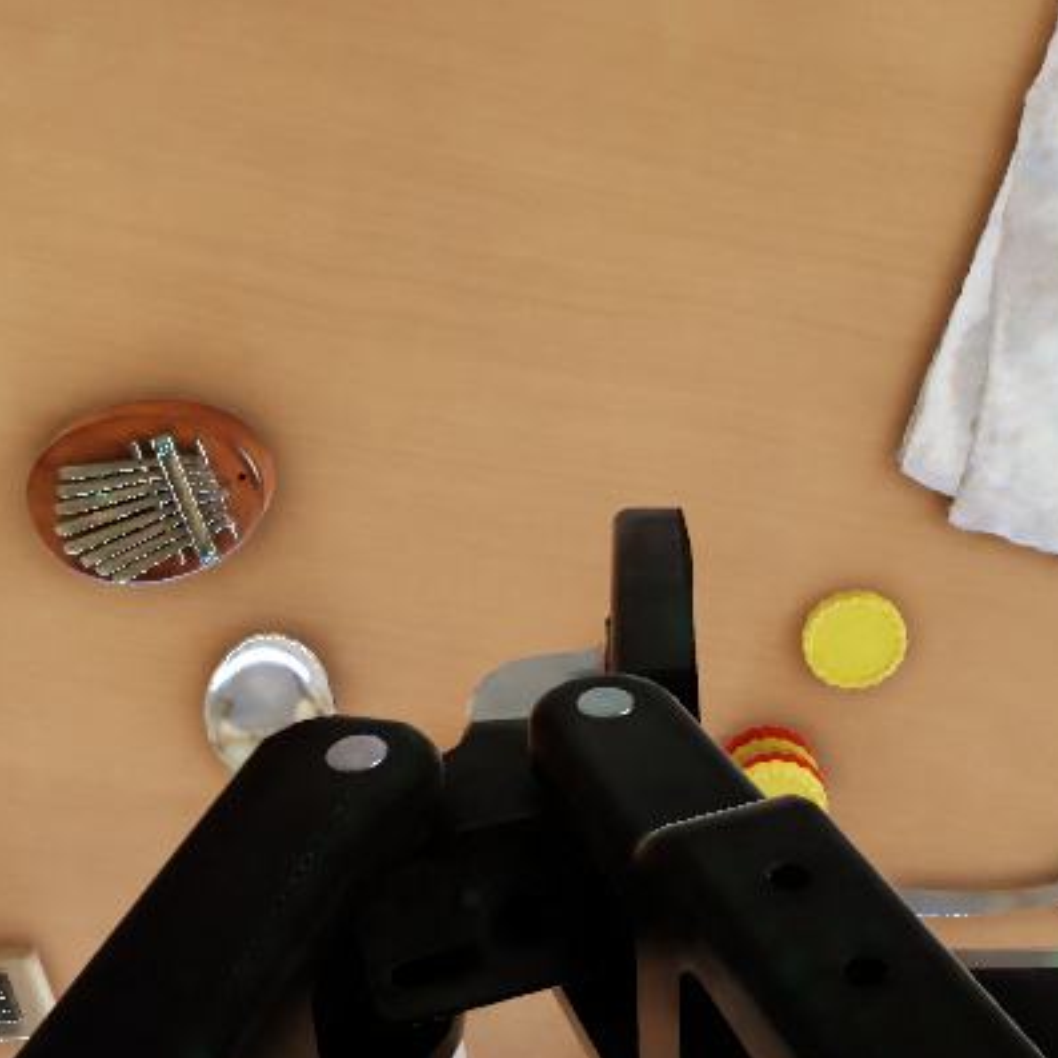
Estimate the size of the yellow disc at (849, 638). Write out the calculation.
Actual size ≈ 3.3 cm
Edge pixels: (802, 638), (906, 638)
Apparent size = 906 - 802 = 104 px
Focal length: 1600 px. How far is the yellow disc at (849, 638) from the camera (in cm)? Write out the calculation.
Depth = focal length × actual size / apparent size = 1600 × 3.3 / 104 = 50.8 cm
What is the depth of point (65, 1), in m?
0.425
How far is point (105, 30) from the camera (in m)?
0.428
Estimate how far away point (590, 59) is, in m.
0.432
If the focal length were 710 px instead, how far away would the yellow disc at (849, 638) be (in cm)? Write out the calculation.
Depth = focal length × actual size / apparent size = 710 × 3.3 / 104 = 22.5 cm
